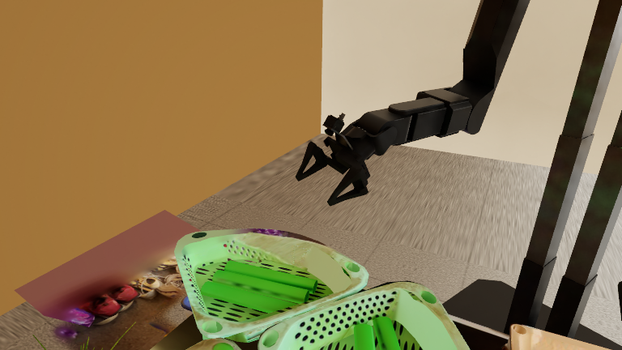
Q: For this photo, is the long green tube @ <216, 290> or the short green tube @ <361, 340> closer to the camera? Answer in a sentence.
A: Measured from the camera, the closer of the long green tube @ <216, 290> and the short green tube @ <361, 340> is the short green tube.
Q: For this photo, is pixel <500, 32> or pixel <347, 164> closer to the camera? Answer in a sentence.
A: Measured from the camera, the closer of pixel <500, 32> and pixel <347, 164> is pixel <347, 164>.
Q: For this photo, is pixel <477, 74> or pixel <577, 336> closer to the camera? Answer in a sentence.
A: Measured from the camera, the closer of pixel <477, 74> and pixel <577, 336> is pixel <477, 74>.
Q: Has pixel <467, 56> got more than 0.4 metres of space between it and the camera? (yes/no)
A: yes
